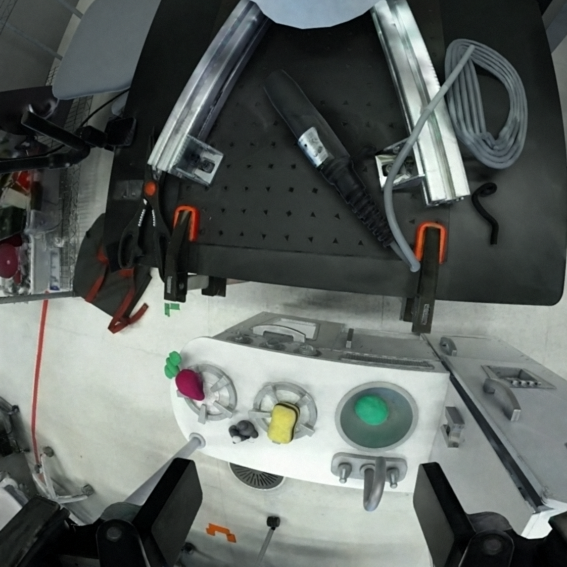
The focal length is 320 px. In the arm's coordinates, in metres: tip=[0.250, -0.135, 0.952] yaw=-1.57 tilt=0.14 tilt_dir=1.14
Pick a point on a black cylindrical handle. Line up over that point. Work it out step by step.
Black cylindrical handle: at (339, 161)
Spot straight below the gripper: (359, 282)
Gap right in the image ≈ -0.003 m
Gap up in the image ≈ 0.169 m
Image right, in the arm's axes = (cos(yaw), sin(yaw)) = (cos(-1.57), sin(-1.57)) = (0.001, -1.000)
Image up, in the arm's axes = (-sin(yaw), cos(yaw)) = (1.000, 0.001)
Move = gap right × image right + gap up × image up = -0.003 × (0.001, -1.000) + 0.169 × (1.000, 0.001) = (0.169, 0.003) m
Goal = tip + move = (0.250, -0.135) + (0.169, 0.003) = (0.419, -0.132) m
Distance to move = √(0.169² + 0.003²) = 0.169 m
Lined up before the move (within 0.02 m)? 0.169 ≥ 0.02, so no
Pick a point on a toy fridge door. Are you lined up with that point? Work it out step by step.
Toy fridge door: at (551, 442)
Spot straight below the gripper: (359, 282)
Gap right in the image ≈ 0.250 m
Gap up in the image ≈ -0.143 m
Image right, in the arm's axes = (cos(yaw), sin(yaw)) = (cos(-1.57), sin(-1.57)) = (0.001, -1.000)
Image up, in the arm's axes = (-sin(yaw), cos(yaw)) = (1.000, 0.001)
Move = gap right × image right + gap up × image up = 0.250 × (0.001, -1.000) + (-0.143) × (1.000, 0.001) = (-0.143, -0.250) m
Goal = tip + move = (0.250, -0.135) + (-0.143, -0.250) = (0.107, -0.385) m
Distance to move = √((-0.143)² + (-0.250)²) = 0.288 m
Lined up (within 0.02 m)? 0.288 ≥ 0.02, so no
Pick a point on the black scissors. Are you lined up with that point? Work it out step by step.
Black scissors: at (155, 177)
Spot straight below the gripper: (359, 282)
Gap right in the image ≈ -0.236 m
Gap up in the image ≈ 0.178 m
Image right, in the arm's axes = (cos(yaw), sin(yaw)) = (cos(-1.57), sin(-1.57)) = (0.001, -1.000)
Image up, in the arm's axes = (-sin(yaw), cos(yaw)) = (1.000, 0.001)
Move = gap right × image right + gap up × image up = -0.236 × (0.001, -1.000) + 0.178 × (1.000, 0.001) = (0.178, 0.236) m
Goal = tip + move = (0.250, -0.135) + (0.178, 0.236) = (0.428, 0.101) m
Distance to move = √(0.178² + 0.236²) = 0.296 m
Lined up (within 0.02 m)? 0.296 ≥ 0.02, so no
